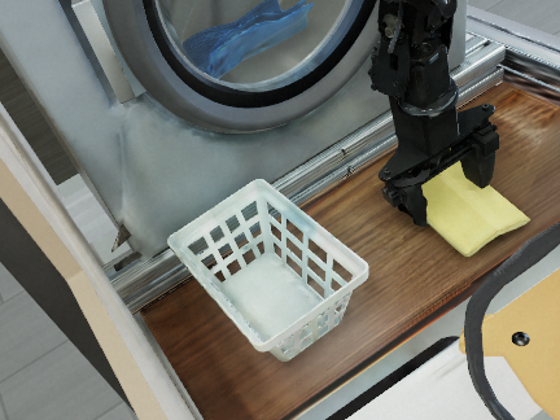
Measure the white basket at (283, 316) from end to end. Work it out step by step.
True size: about 14.4 cm
Endpoints: (221, 201), (331, 329)
Size in pixels = sqrt((331 - 221)^2 + (329 - 201)^2) = 169 px
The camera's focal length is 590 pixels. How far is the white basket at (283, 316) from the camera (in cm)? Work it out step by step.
Distance from the camera = focal length * true size / size in pixels = 590 * 14.4 / 169 = 50.3 cm
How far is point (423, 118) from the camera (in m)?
0.403
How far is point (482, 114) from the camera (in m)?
0.439
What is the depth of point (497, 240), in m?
0.479
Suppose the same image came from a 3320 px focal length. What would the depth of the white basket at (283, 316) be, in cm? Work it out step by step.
Distance from the camera = focal length * true size / size in pixels = 3320 * 14.4 / 169 = 282.9 cm
